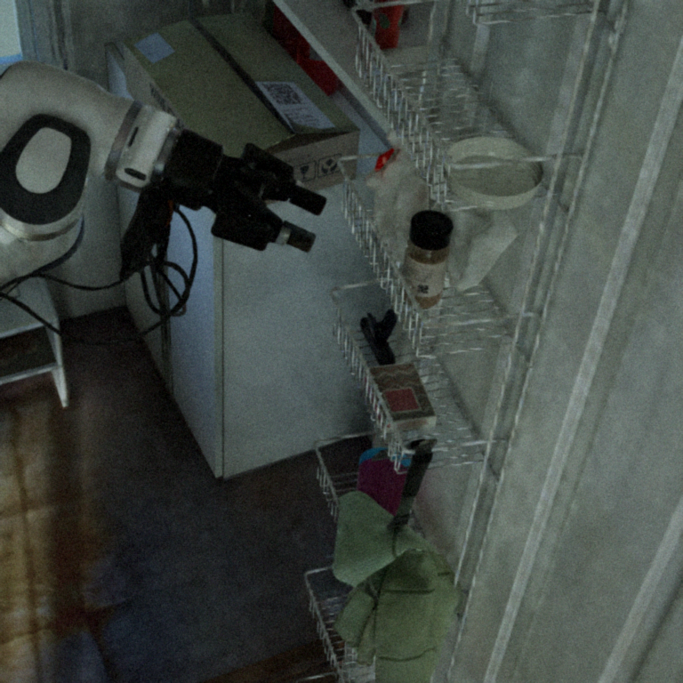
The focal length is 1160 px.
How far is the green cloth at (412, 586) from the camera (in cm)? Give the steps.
Actual span ≈ 14.0 cm
Opposite edges: (355, 586), (461, 586)
Span in the image = 461 - 355 = 106 px
Distance = focal length * actual span / span in the image = 1160 * 14.0 / 106 = 153.2 cm
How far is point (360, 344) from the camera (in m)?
2.567
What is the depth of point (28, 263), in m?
1.220
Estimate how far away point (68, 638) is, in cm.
234.5
